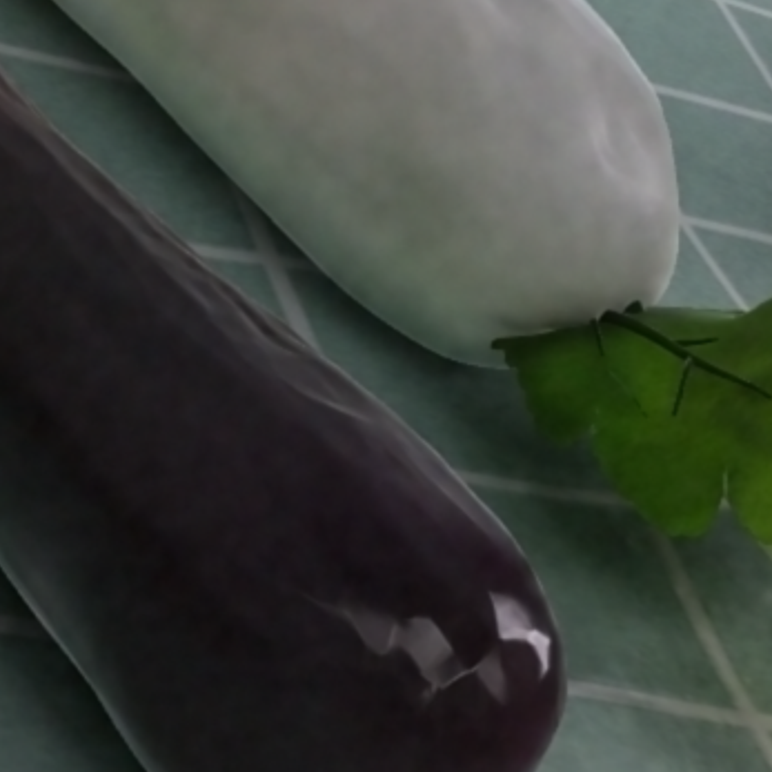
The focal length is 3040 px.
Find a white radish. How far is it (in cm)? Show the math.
Position in the image: (348, 21)
Edge pixels: (422, 345), (660, 108)
Size in the image = sqrt((660 - 422)^2 + (345 - 108)^2) = 336 px
Real size: about 4.7 cm
Distance = focal length * real size / size in the image = 3040 * 4.7 / 336 = 42.5 cm
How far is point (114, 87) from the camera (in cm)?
44.4
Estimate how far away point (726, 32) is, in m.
0.570
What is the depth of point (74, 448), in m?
0.317
